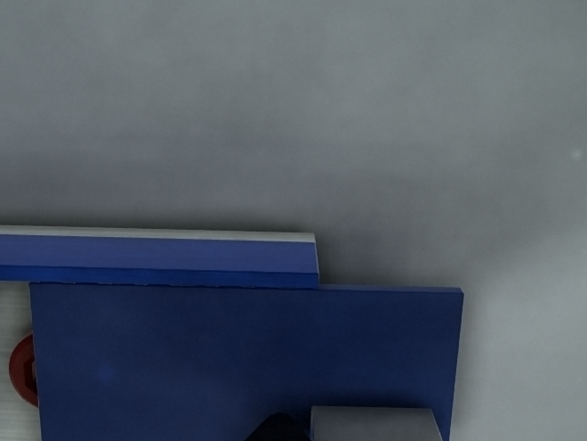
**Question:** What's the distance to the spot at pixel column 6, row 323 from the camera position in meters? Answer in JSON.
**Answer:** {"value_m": 0.145}

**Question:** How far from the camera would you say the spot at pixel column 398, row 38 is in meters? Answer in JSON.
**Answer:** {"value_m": 0.136}

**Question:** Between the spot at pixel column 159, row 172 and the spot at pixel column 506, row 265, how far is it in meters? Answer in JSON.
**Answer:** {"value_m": 0.073}

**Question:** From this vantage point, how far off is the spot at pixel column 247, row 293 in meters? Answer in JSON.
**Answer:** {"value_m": 0.126}

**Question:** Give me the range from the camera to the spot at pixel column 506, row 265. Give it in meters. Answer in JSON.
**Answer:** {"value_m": 0.149}

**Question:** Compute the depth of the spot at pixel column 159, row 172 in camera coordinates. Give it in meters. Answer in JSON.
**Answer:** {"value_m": 0.143}

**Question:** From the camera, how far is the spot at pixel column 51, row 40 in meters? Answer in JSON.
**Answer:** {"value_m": 0.136}

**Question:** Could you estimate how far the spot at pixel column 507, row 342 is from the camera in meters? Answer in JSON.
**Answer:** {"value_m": 0.154}

